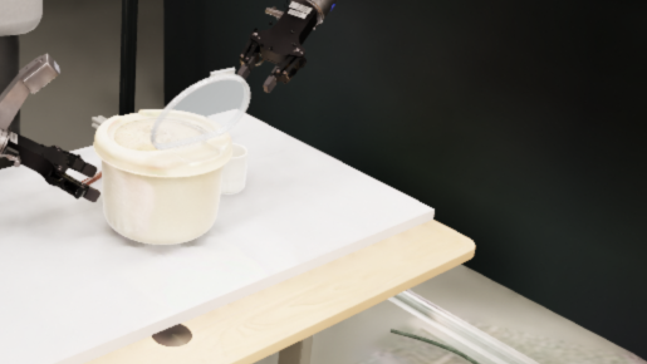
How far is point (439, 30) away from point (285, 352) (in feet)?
3.694

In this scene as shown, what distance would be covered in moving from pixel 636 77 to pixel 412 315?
2.622 feet

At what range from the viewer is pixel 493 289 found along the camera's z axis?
2.774 m

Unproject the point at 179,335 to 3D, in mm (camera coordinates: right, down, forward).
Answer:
(-187, 199, 1302)

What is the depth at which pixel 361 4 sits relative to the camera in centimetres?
284.2

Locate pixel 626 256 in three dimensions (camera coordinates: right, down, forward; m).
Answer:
(0.710, 0.174, 2.475)

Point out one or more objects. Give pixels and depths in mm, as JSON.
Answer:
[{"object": "clear container lid", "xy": [207, 143], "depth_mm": 1439}, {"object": "cream rice container", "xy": [128, 203], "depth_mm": 1414}]

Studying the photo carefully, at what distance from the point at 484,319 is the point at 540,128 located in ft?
1.657

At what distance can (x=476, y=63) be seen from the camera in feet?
8.572

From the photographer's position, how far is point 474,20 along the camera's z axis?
2.577 m

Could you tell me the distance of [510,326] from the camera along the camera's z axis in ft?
8.570

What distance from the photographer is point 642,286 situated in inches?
97.25

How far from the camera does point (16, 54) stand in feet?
5.509

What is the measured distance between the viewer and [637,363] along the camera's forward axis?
2.524m
